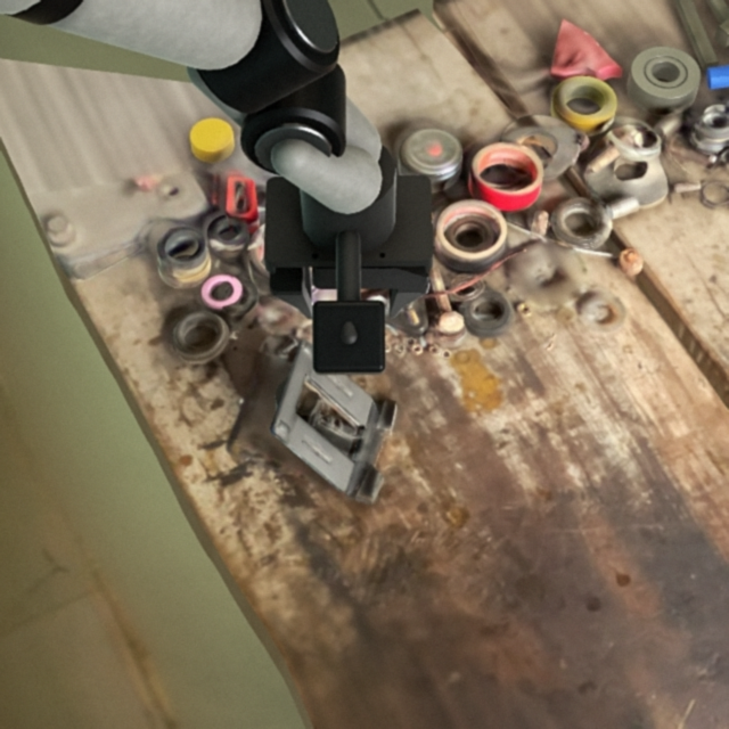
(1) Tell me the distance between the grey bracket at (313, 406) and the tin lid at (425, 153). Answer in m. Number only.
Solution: 0.233
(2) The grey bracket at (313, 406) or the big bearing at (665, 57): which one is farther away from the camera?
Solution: big bearing
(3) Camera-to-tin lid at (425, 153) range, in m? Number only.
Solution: 1.106
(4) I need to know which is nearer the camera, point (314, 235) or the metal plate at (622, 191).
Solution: point (314, 235)
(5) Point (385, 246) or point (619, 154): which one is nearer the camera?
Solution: point (385, 246)
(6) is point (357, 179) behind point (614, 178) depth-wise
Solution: no
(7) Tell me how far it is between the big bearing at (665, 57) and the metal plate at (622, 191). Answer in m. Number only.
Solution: 0.128
